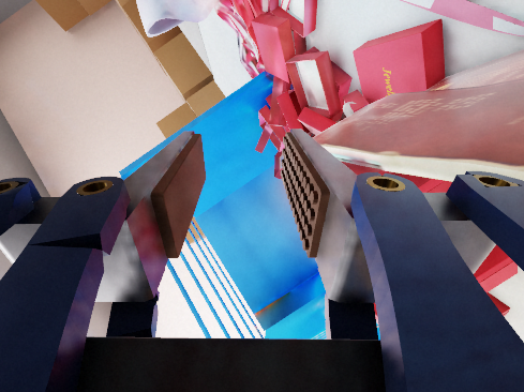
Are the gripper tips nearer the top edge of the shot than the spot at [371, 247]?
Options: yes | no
yes
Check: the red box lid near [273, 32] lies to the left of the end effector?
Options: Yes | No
No
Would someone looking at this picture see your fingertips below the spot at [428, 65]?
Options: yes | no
yes
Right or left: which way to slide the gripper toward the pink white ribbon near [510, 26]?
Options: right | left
right
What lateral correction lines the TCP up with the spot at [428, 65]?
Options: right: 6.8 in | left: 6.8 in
right: 6.8 in
